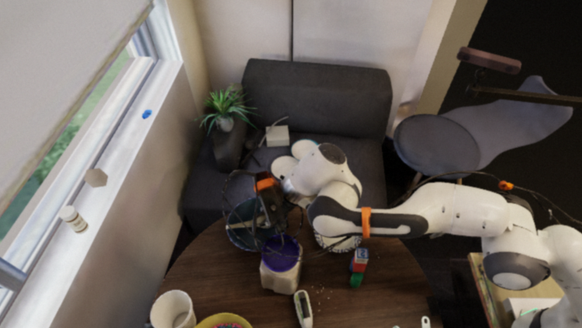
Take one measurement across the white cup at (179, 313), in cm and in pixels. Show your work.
True span ≈ 10.4 cm
Edge pixels: (152, 307), (195, 317)
Span in the image = √((195 - 152)² + (317 - 307)²) = 44 px
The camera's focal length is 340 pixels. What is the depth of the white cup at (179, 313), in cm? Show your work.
Distance = focal length · true span / span in the image = 340 · 10.4 / 44 = 80.4 cm
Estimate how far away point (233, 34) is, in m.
2.142
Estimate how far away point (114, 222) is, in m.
1.331
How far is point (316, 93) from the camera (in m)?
2.037
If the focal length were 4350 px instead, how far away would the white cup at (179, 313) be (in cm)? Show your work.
Distance = focal length · true span / span in the image = 4350 · 10.4 / 44 = 1028.2 cm
